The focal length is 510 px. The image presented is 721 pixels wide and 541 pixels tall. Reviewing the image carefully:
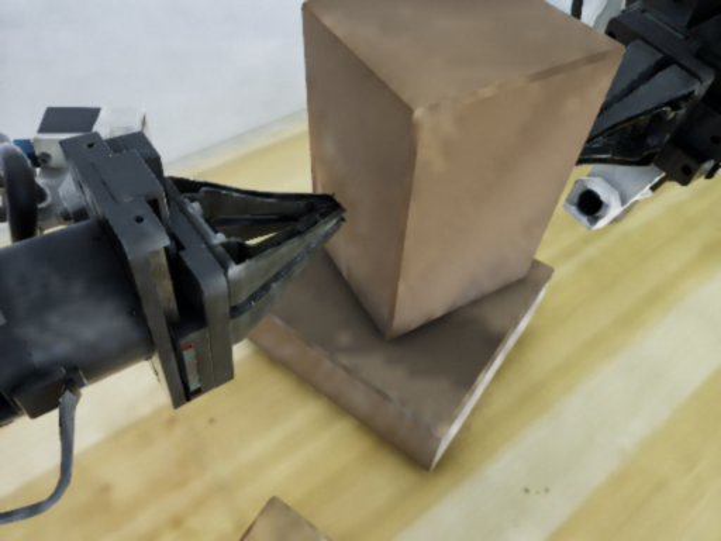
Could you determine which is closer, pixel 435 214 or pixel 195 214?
pixel 195 214

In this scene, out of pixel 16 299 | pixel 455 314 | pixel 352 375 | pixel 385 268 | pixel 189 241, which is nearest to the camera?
pixel 16 299

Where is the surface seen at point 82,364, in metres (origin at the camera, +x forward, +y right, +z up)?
(0.170, -0.092, -0.031)

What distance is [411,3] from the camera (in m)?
0.243

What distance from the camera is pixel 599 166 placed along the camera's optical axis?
0.375 metres

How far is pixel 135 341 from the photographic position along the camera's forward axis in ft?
0.586

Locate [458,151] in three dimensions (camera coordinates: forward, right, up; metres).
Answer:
(0.213, 0.041, 0.049)

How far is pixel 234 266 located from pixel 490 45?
0.469 ft

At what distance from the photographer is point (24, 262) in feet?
0.540

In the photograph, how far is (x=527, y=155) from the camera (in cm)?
24.1

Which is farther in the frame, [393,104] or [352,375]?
[352,375]

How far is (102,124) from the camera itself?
0.237 metres

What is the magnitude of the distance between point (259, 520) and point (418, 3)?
0.814ft

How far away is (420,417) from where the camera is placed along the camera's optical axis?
0.281 m

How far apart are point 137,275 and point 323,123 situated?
0.483 feet

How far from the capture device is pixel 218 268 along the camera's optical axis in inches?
7.15

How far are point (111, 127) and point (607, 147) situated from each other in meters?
0.275
